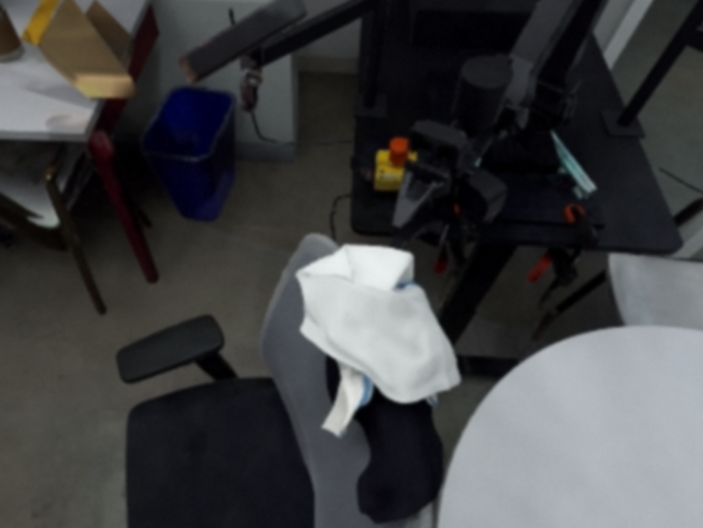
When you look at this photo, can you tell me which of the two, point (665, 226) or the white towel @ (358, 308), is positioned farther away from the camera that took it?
Point (665, 226).
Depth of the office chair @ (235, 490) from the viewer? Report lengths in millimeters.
916 millimetres.
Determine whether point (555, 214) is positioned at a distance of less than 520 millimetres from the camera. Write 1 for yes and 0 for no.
0
